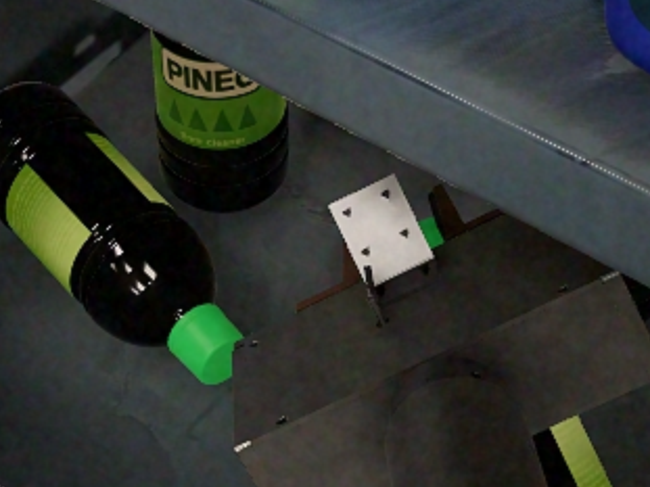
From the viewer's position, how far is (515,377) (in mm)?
648

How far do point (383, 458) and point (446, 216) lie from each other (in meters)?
0.134

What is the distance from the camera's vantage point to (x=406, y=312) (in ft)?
2.233

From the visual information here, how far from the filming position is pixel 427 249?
704 millimetres

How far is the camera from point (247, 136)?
95.1cm

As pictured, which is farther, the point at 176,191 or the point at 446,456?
the point at 176,191

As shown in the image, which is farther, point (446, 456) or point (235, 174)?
point (235, 174)

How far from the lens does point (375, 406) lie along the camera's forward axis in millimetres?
649

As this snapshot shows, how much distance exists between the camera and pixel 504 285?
66.3 cm

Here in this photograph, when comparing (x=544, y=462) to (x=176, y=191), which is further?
(x=176, y=191)

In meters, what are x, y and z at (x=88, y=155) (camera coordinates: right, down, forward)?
(-0.115, -0.043, 0.929)

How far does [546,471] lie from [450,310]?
11.7 cm

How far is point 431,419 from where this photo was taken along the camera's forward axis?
602 millimetres

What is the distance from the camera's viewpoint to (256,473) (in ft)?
2.154

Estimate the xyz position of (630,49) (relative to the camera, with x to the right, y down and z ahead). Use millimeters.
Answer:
(78, -50, 491)

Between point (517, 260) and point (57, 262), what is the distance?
31.1 centimetres

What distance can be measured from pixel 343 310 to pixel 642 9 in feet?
0.827
